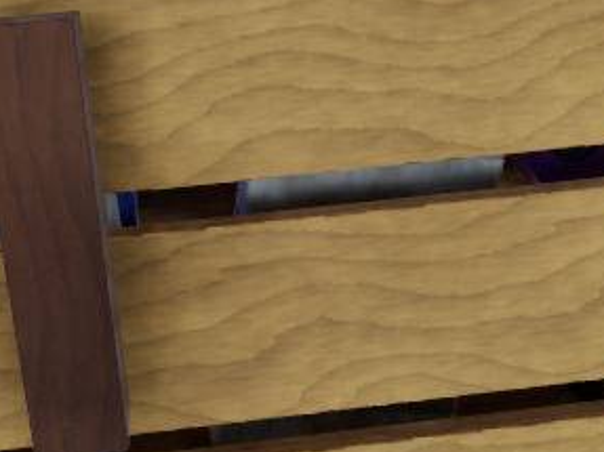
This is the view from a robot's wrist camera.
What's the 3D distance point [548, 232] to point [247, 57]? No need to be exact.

about 7 cm

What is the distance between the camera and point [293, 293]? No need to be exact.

about 21 cm

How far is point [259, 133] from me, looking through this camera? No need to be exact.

about 20 cm

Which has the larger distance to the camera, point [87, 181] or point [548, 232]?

point [548, 232]

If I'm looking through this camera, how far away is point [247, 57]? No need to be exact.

about 20 cm

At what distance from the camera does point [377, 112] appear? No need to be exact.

about 20 cm

